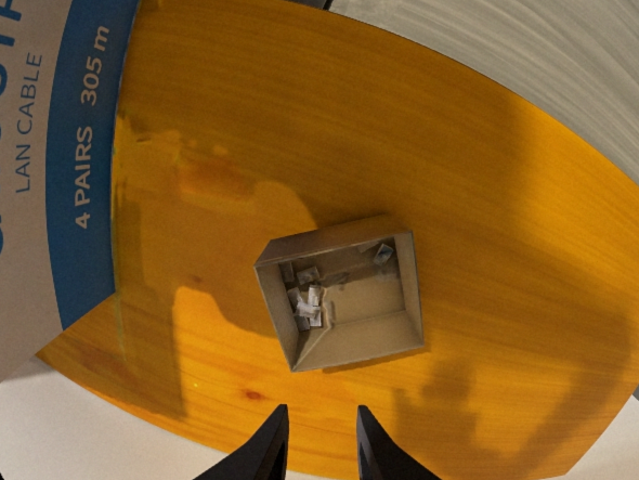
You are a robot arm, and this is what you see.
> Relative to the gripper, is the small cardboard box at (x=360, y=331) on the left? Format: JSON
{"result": false}
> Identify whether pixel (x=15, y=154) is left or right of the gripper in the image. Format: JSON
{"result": "left"}
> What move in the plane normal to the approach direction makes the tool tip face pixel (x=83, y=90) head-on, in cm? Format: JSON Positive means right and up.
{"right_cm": -23.9, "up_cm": 17.9}
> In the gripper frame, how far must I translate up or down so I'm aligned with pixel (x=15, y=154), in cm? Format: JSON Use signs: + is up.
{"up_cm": 11.9}
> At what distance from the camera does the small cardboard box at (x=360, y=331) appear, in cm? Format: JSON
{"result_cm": 32.5}
